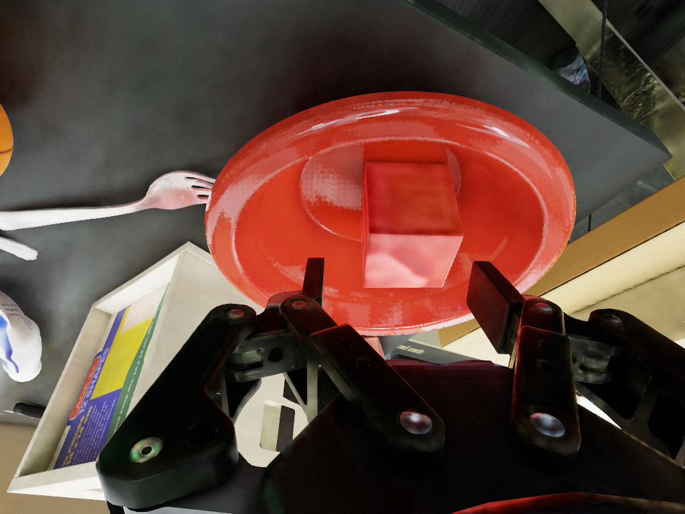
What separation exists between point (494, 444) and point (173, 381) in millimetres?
69

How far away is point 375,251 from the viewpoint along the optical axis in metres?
0.194

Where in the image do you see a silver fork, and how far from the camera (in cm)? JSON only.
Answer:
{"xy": [166, 186], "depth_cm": 22.1}

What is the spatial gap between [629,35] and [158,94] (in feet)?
3.445

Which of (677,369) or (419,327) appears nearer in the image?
(677,369)

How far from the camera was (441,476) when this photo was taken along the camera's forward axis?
0.226 ft

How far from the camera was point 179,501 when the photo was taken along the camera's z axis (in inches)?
2.80

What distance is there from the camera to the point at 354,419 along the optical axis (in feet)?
0.266

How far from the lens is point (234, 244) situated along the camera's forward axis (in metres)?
0.186

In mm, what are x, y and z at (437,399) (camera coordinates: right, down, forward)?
(21, 32, 86)

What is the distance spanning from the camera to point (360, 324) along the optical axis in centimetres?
25.5

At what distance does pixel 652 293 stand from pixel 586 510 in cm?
27.2

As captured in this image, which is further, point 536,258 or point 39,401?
point 39,401

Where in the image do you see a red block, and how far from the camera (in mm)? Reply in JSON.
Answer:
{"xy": [423, 213], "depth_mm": 191}

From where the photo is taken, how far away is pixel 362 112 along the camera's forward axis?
0.129 metres

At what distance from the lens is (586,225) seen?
4.397ft

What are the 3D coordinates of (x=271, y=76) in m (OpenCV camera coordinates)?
(-0.032, -0.080, 0.173)

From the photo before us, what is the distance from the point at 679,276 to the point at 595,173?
0.295 ft
